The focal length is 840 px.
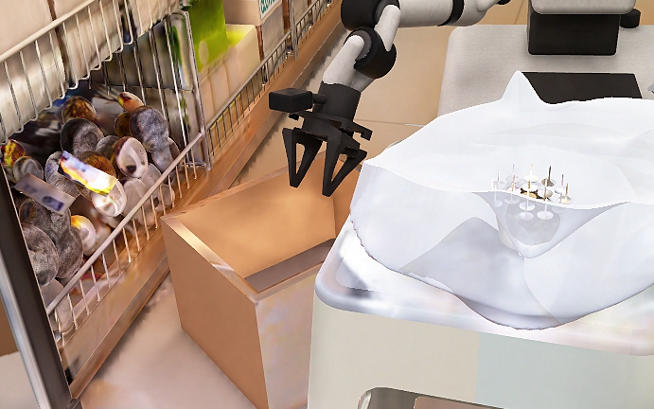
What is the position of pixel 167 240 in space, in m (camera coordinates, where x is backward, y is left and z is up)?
(-1.186, 0.225, -0.050)

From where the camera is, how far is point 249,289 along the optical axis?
102.5 centimetres

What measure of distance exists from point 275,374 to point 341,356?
48.3 centimetres

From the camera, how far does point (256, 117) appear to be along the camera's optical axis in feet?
5.448

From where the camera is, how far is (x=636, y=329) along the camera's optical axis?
0.542 metres

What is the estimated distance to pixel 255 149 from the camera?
1.753 m

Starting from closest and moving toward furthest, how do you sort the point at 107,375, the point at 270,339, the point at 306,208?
the point at 270,339
the point at 107,375
the point at 306,208

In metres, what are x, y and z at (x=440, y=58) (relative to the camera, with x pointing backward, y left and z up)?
(-2.112, -0.285, 0.367)

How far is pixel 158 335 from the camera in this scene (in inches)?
50.10

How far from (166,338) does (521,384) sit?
793 millimetres

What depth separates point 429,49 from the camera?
216.4 centimetres

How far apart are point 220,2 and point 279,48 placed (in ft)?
1.153

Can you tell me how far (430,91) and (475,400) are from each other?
142.4cm

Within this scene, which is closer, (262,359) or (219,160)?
(262,359)

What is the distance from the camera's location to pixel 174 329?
1282mm

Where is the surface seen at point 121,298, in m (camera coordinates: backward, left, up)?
(-1.202, 0.292, -0.134)

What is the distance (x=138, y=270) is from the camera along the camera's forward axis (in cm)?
124.3

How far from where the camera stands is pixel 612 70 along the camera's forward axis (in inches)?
58.98

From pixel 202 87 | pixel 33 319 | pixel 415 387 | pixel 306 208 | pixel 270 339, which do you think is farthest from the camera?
pixel 202 87

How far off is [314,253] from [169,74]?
0.379 meters

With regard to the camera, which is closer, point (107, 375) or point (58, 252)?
point (58, 252)

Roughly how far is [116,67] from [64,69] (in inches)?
14.99

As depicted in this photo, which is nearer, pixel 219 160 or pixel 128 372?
pixel 128 372
